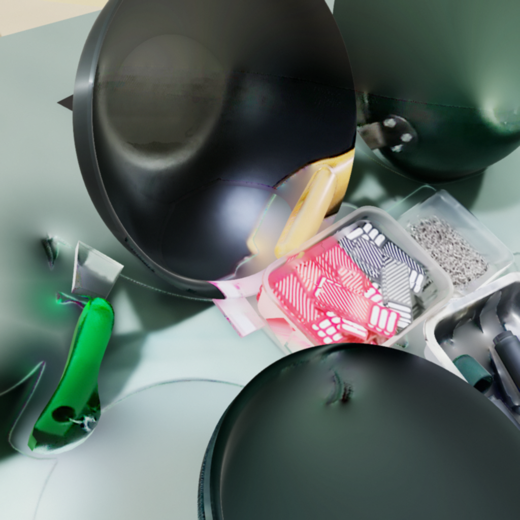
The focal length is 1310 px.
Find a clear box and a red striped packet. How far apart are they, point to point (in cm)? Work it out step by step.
Clear box: at (267, 310), depth ~ 124.3 cm
Red striped packet: at (370, 307), depth ~ 125.9 cm
Gap across the image ~ 9.9 cm
Depth gap = 125.9 - 124.3 = 1.6 cm
Total distance = sqrt(gap across the image**2 + depth gap**2) = sqrt(9.9**2 + 1.6**2) = 10.0 cm
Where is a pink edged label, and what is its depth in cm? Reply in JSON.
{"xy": [244, 311], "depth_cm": 124.6}
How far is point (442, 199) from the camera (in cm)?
142.3
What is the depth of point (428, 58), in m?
1.33
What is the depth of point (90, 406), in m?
1.09
